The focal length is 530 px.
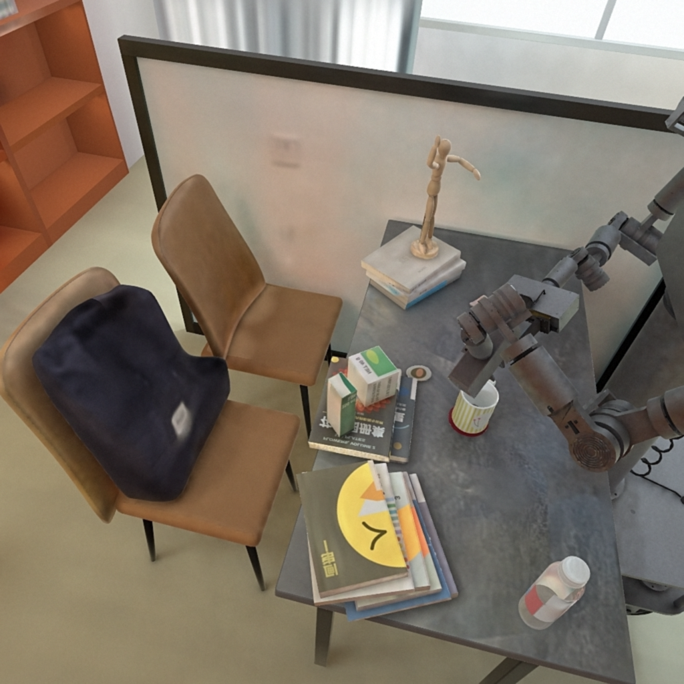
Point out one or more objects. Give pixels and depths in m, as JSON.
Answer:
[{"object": "navy rucksack", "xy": [119, 338], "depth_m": 1.221}, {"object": "beige wooden mannequin", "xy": [421, 244], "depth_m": 1.424}, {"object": "chair", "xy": [182, 242], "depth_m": 1.466}]

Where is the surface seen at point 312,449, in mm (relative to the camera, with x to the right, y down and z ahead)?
(-108, 400, 1956)

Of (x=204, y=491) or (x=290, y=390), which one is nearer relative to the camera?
(x=204, y=491)

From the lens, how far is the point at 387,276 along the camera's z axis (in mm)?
1376

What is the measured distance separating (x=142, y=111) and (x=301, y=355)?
0.901m

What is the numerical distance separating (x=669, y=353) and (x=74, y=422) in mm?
1227

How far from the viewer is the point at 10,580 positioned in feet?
5.216

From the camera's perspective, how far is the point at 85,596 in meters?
1.568

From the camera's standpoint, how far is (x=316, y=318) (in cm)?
184.1

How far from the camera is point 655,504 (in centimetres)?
140.1

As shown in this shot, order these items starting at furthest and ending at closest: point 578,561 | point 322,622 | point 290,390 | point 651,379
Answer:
point 290,390, point 322,622, point 651,379, point 578,561

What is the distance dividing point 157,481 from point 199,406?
222 millimetres

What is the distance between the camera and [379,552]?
0.844 m

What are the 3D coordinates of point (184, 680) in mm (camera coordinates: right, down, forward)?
(-428, 923, 1434)

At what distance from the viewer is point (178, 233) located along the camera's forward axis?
1457 millimetres

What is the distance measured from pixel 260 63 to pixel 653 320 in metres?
1.176

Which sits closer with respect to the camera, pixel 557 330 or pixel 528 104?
pixel 557 330

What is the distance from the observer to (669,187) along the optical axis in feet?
4.062
